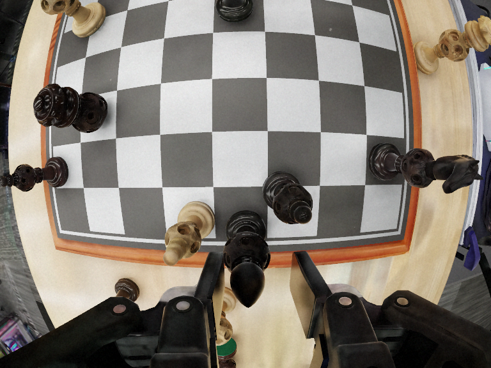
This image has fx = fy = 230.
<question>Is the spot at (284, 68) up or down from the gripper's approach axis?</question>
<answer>up</answer>
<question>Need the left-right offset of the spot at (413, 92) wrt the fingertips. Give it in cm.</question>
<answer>right: 14.2 centimeters</answer>
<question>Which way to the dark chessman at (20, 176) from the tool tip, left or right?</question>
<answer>left</answer>
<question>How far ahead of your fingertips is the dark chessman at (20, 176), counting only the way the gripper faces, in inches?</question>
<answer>0.5 inches</answer>
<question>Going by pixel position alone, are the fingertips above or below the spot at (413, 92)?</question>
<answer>below</answer>
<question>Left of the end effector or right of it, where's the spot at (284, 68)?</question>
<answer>right</answer>
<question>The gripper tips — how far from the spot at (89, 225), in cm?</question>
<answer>16.0 centimeters</answer>
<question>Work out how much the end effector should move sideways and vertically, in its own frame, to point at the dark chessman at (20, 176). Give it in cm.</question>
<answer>left: 17.3 centimeters / up: 4.5 centimeters</answer>
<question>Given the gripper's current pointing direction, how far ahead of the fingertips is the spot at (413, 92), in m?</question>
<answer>0.065 meters</answer>
